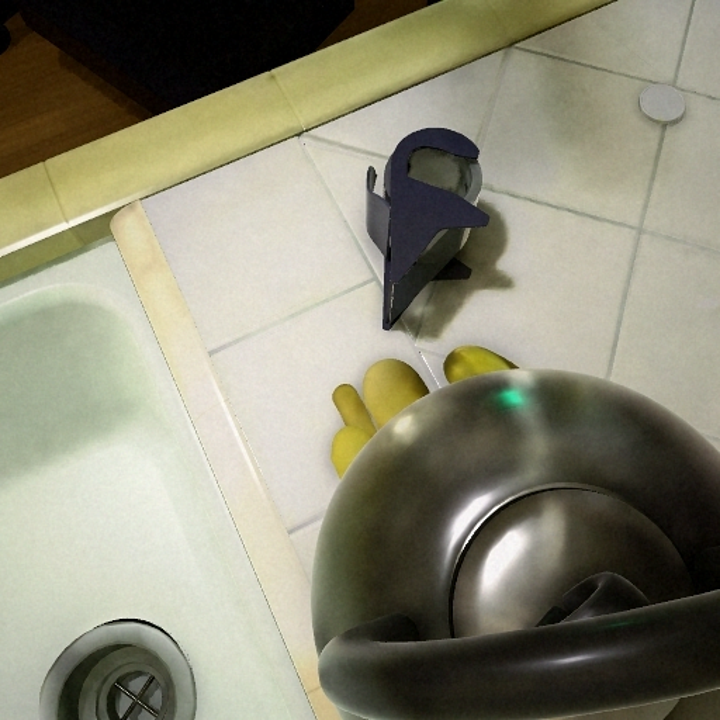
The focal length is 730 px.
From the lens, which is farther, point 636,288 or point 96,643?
point 96,643

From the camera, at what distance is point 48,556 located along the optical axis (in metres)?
0.549

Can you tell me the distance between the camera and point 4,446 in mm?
549

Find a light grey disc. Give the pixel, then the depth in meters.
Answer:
(665, 107), 0.452 meters

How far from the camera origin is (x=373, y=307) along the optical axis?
1.359ft

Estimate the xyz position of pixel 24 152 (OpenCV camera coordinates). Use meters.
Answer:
(-0.710, -0.439, 1.539)

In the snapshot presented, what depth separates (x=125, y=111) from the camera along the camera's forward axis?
5.151 ft

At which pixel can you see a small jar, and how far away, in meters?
(439,197), 0.372 meters

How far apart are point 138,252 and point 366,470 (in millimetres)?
229

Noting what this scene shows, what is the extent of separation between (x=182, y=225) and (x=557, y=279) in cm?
22.3

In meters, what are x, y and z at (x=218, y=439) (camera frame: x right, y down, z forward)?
(-0.076, 0.043, 0.391)

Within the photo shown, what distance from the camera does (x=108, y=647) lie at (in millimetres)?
552

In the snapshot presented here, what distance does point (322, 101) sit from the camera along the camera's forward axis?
18.06 inches

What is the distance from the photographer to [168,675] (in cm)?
55.4

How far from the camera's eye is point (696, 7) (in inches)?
19.04

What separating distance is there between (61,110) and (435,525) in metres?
1.607

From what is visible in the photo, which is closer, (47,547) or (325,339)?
(325,339)

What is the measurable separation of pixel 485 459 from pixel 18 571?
1.444ft

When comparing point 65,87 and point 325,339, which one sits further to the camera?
point 65,87
